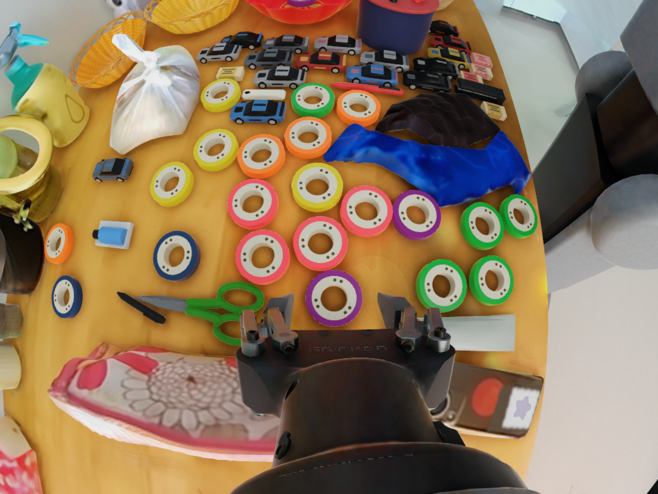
Q: Estimate, in the real 3D scene, the distance from the purple tape roll @ (315, 294) to the blue cloth @ (503, 159). Measure in inches. Leave out the unit.
A: 10.7
Q: Estimate, in the real 3D scene, the distance from the white tied plastic bag @ (173, 94) to the pink tape roll @ (357, 198). Measure in inches. Leave out the unit.
A: 10.0
Q: Estimate, in the real 3D scene, the distance from pixel (458, 153) to the floral pouch @ (145, 393). Measure in inches. Leave out the unit.
A: 14.9
